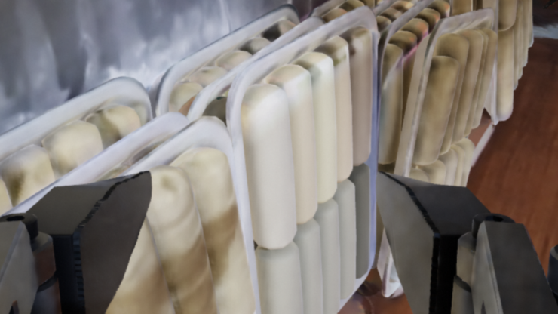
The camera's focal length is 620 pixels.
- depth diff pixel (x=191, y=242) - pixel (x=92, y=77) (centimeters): -6.5
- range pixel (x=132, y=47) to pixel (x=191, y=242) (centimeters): 12.6
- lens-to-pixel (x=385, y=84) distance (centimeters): 40.5
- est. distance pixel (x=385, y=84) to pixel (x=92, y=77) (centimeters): 19.5
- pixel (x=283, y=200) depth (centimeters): 29.9
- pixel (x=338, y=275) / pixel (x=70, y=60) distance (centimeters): 20.3
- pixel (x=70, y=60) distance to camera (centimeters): 27.4
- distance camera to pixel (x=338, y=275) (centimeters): 38.1
